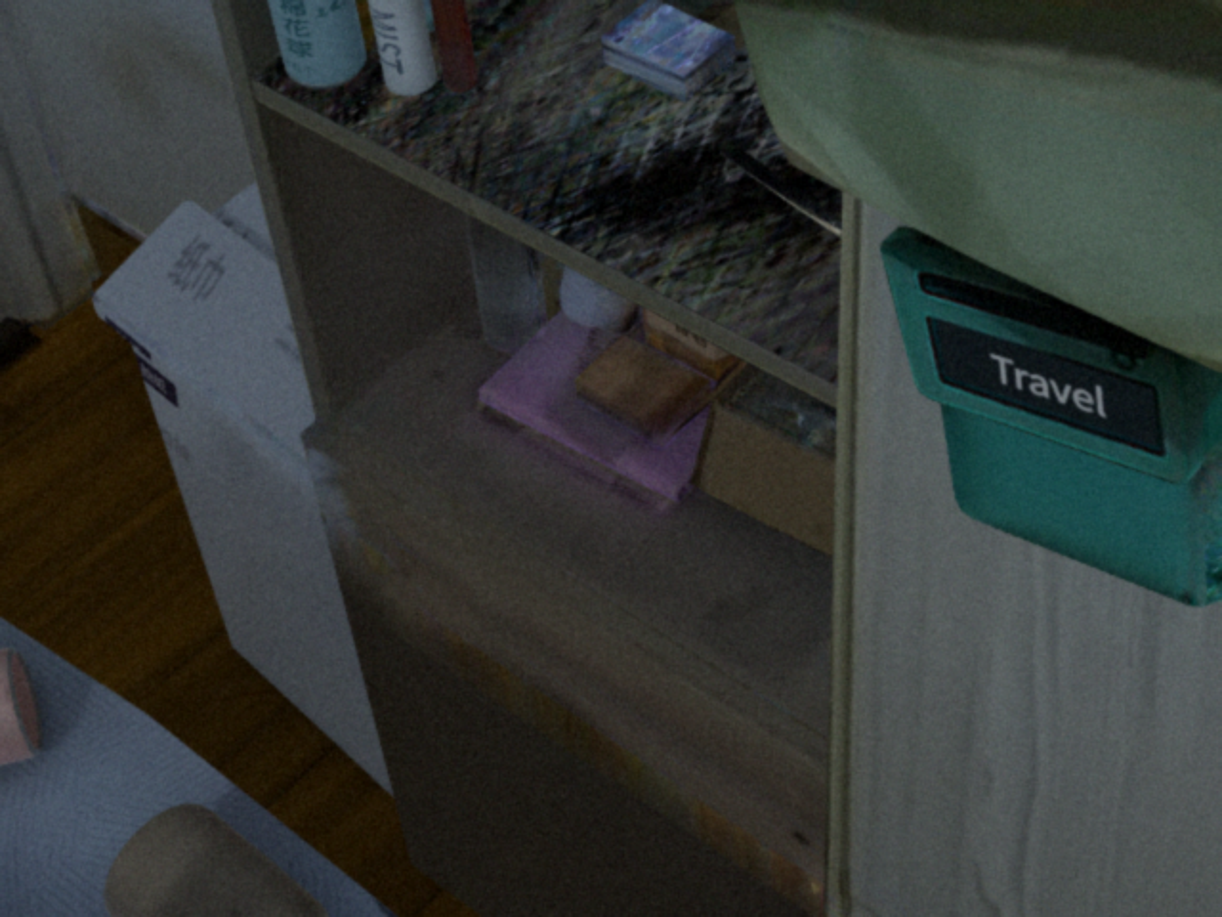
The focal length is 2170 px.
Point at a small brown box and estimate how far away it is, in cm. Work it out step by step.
Position in the image: (653, 407)
Endpoints: (621, 423), (661, 353)
Size in the image = sqrt((661 - 621)^2 + (423 - 353)^2) = 81 px
Real size ≈ 5.9 cm
Distance = focal length * real size / size in the image = 2170 * 5.9 / 81 = 158.1 cm
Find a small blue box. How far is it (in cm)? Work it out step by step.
Position in the image: (682, 50)
Endpoints: (616, 23), (719, 74)
Size in the image = sqrt((719 - 616)^2 + (74 - 23)^2) = 115 px
Real size ≈ 6.8 cm
Distance = focal length * real size / size in the image = 2170 * 6.8 / 115 = 128.3 cm
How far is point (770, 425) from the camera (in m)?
1.406
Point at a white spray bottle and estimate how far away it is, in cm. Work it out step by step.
Position in the image: (409, 25)
Endpoints: (378, 50), (429, 41)
Size in the image = sqrt((429 - 378)^2 + (50 - 41)^2) = 52 px
Real size ≈ 3.0 cm
Distance = focal length * real size / size in the image = 2170 * 3.0 / 52 = 125.2 cm
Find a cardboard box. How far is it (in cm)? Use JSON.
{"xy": [793, 459], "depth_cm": 139.3}
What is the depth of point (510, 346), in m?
1.561
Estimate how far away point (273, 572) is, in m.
1.925
